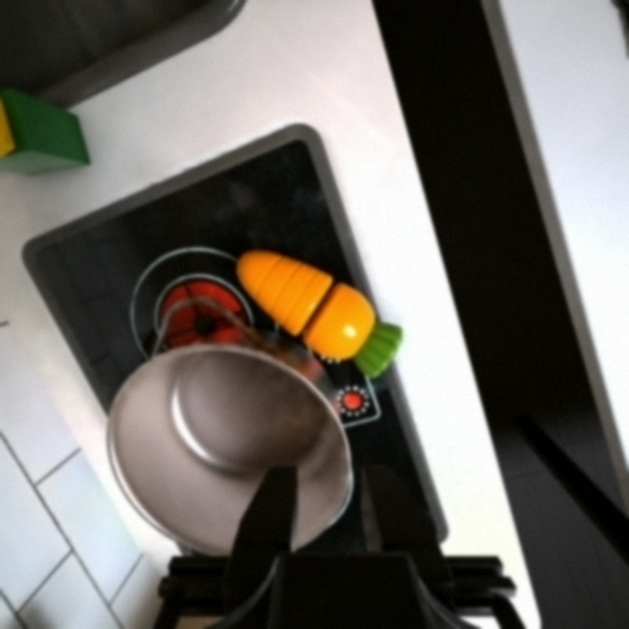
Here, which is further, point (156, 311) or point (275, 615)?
point (156, 311)

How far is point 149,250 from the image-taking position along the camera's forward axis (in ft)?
0.64

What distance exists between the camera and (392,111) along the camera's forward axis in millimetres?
168

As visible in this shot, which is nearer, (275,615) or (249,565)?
(275,615)

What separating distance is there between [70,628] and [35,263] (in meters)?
0.22

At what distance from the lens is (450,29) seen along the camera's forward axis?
618 millimetres

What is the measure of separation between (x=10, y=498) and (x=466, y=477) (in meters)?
0.27

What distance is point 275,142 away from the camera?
0.569ft

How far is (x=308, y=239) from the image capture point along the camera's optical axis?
184mm

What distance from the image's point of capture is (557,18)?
0.24 m

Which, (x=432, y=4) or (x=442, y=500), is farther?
(x=432, y=4)

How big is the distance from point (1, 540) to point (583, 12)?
504mm

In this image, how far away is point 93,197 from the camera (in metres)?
0.19

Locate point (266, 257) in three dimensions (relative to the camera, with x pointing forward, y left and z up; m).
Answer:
(0.164, 0.023, 0.028)

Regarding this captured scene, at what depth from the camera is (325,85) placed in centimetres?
16.8

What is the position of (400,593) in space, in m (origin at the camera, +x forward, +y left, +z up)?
(0.060, -0.016, -0.051)

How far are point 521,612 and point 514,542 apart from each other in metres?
0.06
